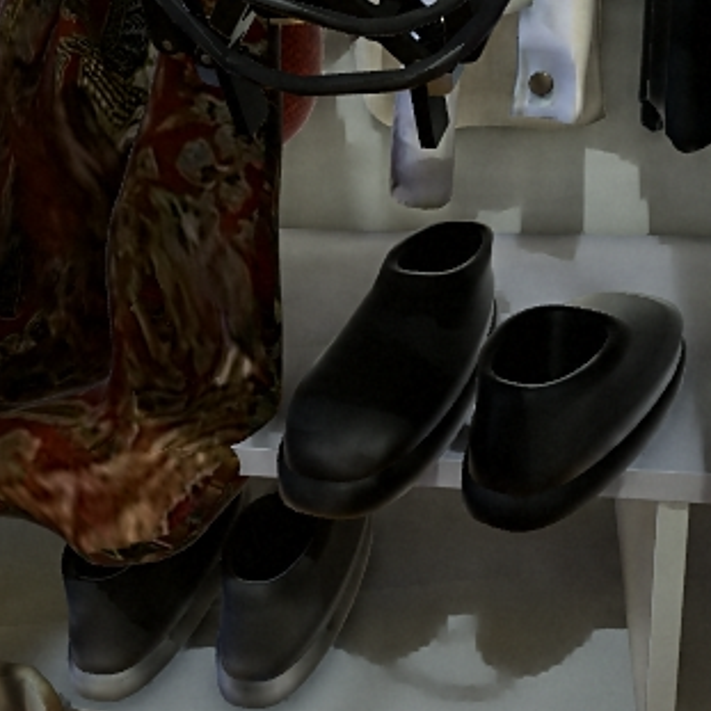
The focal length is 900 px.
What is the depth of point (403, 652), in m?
0.63
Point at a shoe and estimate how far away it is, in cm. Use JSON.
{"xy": [298, 611], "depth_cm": 59.1}
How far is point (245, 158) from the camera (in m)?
0.51
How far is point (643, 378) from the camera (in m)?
0.47
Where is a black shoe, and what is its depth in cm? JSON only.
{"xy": [353, 421], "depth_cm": 44.4}
